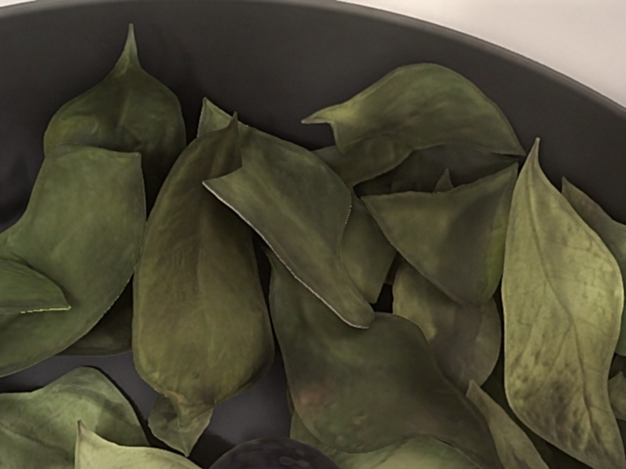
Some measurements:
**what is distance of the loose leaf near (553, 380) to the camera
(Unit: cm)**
11.5

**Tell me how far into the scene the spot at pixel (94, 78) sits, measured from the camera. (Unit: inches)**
4.3

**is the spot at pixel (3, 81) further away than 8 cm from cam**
Yes.

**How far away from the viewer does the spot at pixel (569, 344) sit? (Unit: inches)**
4.6

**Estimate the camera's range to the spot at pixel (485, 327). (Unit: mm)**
113

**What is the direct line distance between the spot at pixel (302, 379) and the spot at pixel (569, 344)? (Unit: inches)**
1.7

